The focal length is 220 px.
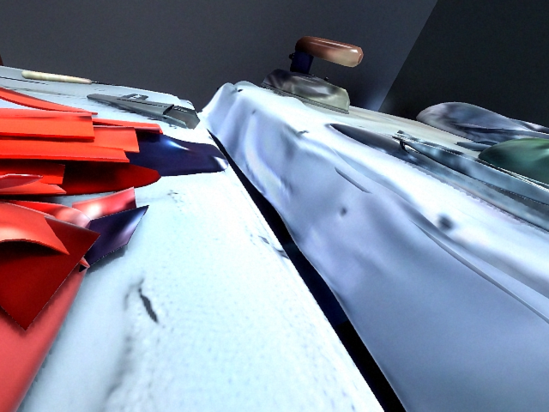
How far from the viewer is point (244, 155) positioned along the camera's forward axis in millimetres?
372

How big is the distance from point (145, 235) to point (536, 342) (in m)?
0.228

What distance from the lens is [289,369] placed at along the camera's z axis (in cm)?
9.4

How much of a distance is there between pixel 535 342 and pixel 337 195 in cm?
15.5

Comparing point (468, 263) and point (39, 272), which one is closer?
point (39, 272)

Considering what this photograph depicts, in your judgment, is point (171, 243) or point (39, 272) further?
point (171, 243)

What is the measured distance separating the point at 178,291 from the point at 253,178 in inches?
10.07

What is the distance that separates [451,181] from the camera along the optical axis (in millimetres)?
222

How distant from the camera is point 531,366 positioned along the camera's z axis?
0.134 metres

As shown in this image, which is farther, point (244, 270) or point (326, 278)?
point (326, 278)

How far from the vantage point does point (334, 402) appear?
0.091 meters

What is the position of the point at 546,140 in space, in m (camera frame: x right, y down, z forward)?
(0.471, -0.115, 0.433)

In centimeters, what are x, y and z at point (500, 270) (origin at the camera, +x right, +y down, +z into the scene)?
(14.6, 4.2, 15.9)

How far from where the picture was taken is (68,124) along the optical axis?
0.442ft

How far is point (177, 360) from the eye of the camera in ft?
0.269

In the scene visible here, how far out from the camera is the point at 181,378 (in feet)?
0.256

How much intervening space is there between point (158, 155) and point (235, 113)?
26.1cm

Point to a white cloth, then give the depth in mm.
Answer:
[477, 356], 144 mm
